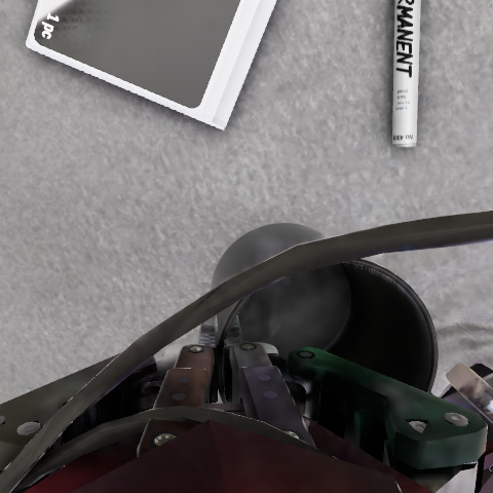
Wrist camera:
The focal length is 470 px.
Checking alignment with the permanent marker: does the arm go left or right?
right

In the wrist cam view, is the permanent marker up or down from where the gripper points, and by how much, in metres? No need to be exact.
0.15 up

